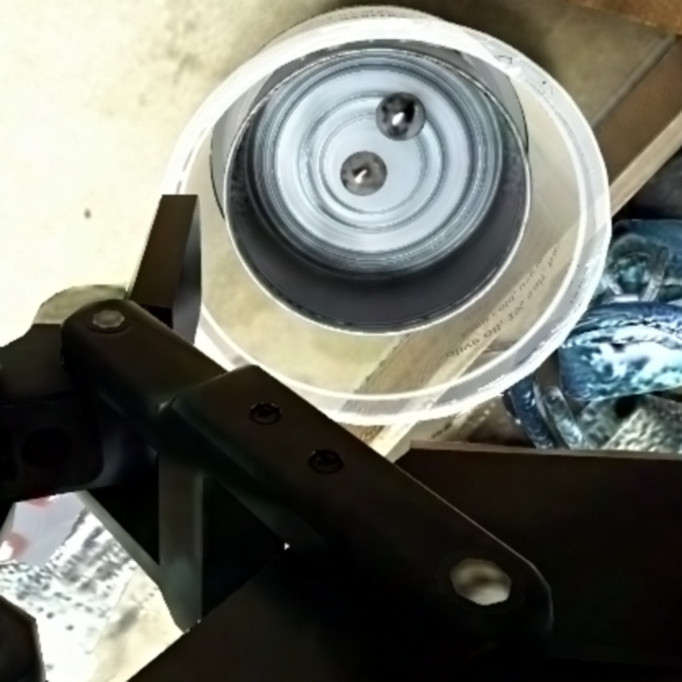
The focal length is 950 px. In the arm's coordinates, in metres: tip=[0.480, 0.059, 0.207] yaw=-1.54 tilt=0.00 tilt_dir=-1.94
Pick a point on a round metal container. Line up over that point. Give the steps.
Round metal container: at (306, 264)
Going straight down, the gripper lands at: (389, 38)
Offset right in the image ≈ -0.020 m
Offset up in the image ≈ -0.073 m
Image right, in the arm's axes = (cos(yaw), sin(yaw)) = (cos(-1.54), sin(-1.54)) = (0.031, -1.000)
Image up, in the arm's axes = (-sin(yaw), cos(yaw)) = (1.000, 0.031)
Move = offset right * image right + offset up * image up = -0.020 * (0.031, -1.000) + (-0.073) * (1.000, 0.031) = (-0.074, 0.018) m
New position = tip + move = (0.480, 0.059) + (-0.074, 0.018) = (0.406, 0.077) m
Length of the move = sqrt((-0.074)^2 + 0.018^2) = 0.076 m
Lined up to begin with (within 0.02 m)? 0.076 >= 0.02, so no
